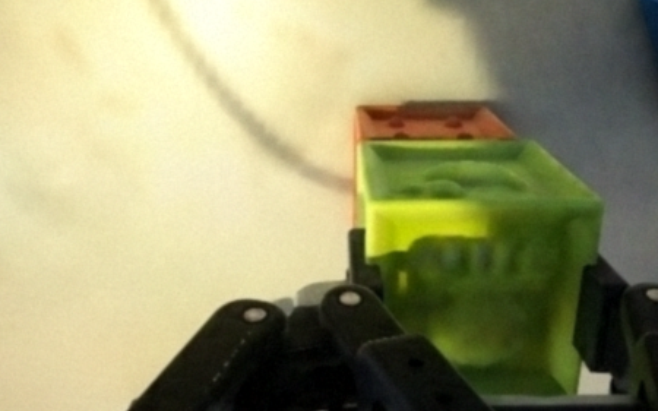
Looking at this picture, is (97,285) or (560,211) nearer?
(560,211)

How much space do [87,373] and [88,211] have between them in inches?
3.23

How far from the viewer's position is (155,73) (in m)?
0.250

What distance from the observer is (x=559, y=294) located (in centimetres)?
14.9

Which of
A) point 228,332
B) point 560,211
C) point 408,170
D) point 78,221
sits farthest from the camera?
point 78,221

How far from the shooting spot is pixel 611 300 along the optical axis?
132mm

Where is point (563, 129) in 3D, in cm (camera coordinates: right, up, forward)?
(9.8, 3.2, 25.5)

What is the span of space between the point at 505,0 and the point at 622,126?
7.3 cm

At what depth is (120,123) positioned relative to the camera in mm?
257

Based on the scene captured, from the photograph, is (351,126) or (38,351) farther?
(38,351)

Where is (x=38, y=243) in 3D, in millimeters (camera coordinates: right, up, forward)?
(-127, -17, 275)

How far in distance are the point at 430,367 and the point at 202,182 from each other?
18.7 cm

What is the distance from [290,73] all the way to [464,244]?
0.130 metres

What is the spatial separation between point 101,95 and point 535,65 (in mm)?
176

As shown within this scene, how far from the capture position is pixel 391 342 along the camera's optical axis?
0.100 metres

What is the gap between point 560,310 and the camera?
15.0 cm

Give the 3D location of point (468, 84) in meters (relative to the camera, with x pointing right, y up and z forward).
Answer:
(0.057, 0.049, 0.249)

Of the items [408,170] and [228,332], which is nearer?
[228,332]

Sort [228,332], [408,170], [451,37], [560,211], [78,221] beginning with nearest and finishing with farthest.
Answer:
[228,332], [560,211], [408,170], [451,37], [78,221]

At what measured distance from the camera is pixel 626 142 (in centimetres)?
25.6

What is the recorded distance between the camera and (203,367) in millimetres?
103

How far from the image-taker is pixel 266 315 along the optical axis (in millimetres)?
118

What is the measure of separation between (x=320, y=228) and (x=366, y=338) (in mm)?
163
